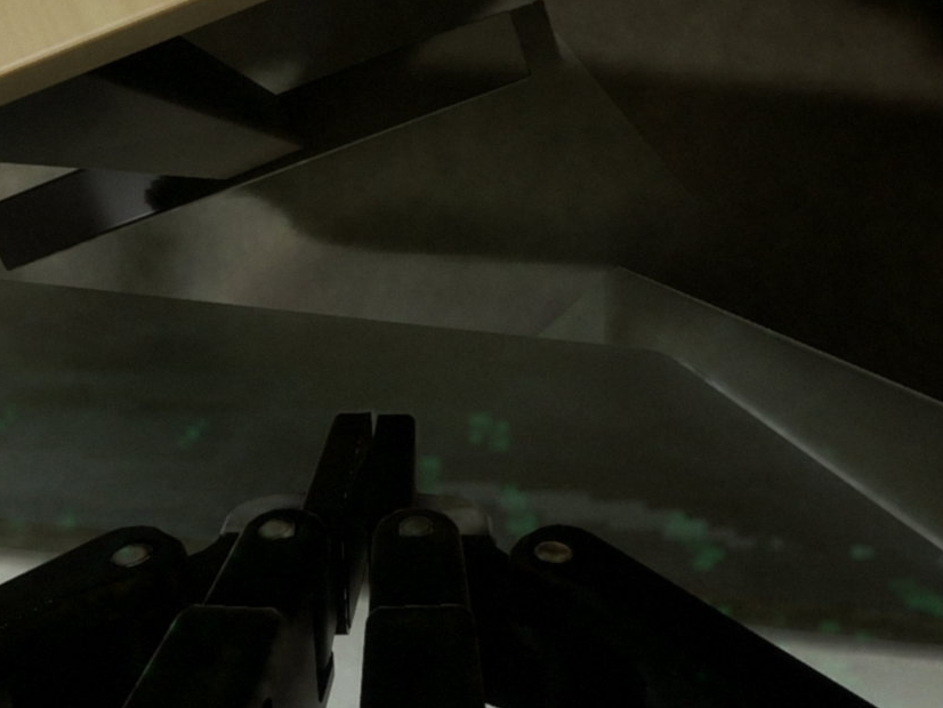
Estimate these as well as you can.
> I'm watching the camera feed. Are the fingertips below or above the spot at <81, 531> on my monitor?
In the picture, the fingertips are above the spot at <81, 531>.
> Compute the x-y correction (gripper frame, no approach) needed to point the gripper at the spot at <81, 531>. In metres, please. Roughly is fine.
It's 0.08 m left and 0.05 m down in the gripper's frame.
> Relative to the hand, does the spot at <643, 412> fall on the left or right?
Confirmed: right.
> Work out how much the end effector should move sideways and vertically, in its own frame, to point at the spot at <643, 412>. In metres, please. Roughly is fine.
Go 0.12 m right and 0.11 m down.
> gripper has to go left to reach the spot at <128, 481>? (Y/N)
Y.
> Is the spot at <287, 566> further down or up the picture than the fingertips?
In the picture, the spot at <287, 566> appears further down.
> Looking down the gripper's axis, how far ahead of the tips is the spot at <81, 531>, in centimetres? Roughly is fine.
Close to 5 cm.
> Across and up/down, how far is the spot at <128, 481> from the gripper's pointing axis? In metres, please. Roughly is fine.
You'd move 0.09 m left and 0.06 m down.
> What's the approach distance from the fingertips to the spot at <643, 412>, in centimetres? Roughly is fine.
Still 25 cm.
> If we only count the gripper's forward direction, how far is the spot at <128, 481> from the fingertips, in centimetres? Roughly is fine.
The spot at <128, 481> is 9 cm ahead.
